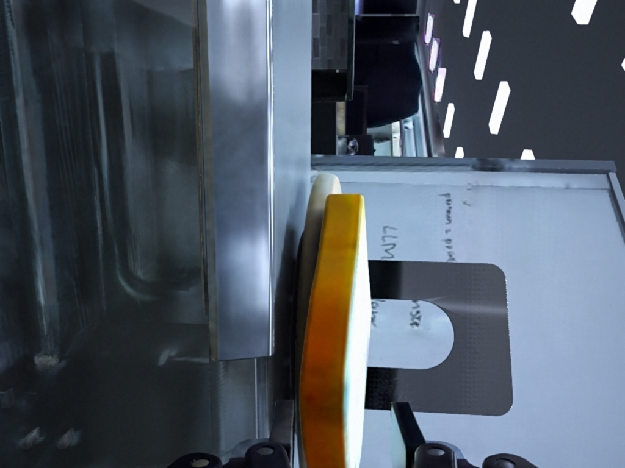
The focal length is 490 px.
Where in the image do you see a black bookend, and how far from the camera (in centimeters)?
[473, 363], 38.7 centimeters

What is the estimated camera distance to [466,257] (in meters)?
1.218

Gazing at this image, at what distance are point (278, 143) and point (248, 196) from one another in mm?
90

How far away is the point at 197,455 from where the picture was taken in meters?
0.144

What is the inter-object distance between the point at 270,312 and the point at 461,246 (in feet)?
3.746

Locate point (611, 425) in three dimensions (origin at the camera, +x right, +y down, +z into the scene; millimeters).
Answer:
(598, 384, 989)

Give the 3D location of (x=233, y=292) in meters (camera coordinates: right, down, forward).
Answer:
(-0.025, 0.018, 0.156)

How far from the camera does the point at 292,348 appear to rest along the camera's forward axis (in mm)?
286

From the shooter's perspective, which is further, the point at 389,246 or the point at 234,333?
the point at 389,246

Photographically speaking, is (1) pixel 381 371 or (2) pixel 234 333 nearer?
(2) pixel 234 333

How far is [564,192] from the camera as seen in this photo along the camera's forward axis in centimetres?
131.4

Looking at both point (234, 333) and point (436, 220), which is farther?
point (436, 220)

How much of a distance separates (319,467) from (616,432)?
1.014m

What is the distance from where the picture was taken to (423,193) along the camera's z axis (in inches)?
52.53

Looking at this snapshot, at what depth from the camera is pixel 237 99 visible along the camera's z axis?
5.65 inches

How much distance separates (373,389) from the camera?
15.23 inches

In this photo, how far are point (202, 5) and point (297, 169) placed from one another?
17.2 centimetres

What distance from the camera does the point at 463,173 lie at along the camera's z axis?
1.358 m
